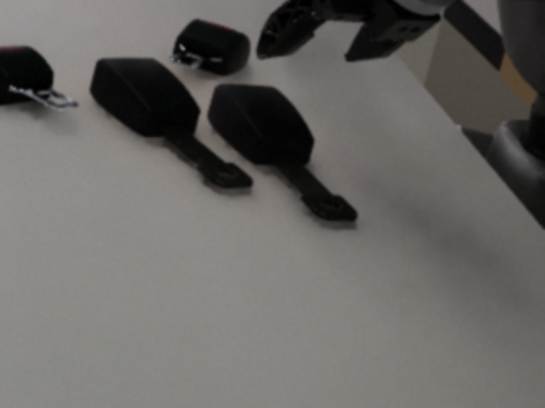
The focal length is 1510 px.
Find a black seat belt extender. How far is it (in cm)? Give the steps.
Position in the image: (220, 50)
Edge pixels: (176, 37), (248, 61)
Size in pixels = √((248 - 176)² + (61 - 37)²) = 76 px
Real size ≈ 6.3 cm
Distance from the camera = focal length · real size / size in pixels = 1510 · 6.3 / 76 = 125.2 cm
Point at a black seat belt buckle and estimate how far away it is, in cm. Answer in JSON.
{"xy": [275, 117], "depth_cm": 101.8}
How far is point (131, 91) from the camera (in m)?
1.019
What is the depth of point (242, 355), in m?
0.759
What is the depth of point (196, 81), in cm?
115.0
